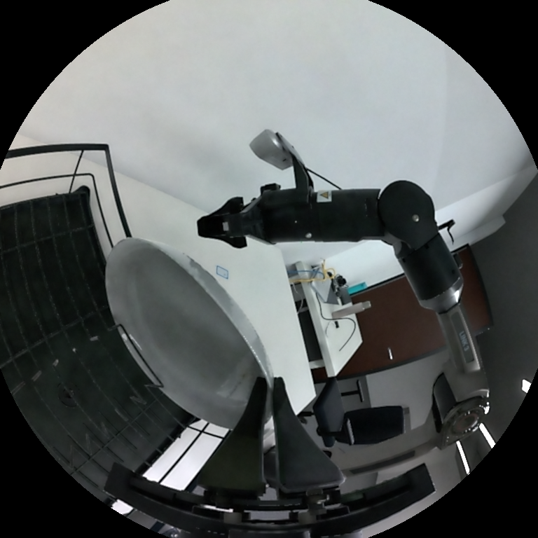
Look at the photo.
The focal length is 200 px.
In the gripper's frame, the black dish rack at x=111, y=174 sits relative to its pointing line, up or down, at 155 mm up.
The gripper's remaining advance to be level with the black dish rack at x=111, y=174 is 118 mm.
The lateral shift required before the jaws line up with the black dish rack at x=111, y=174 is 191 mm left.
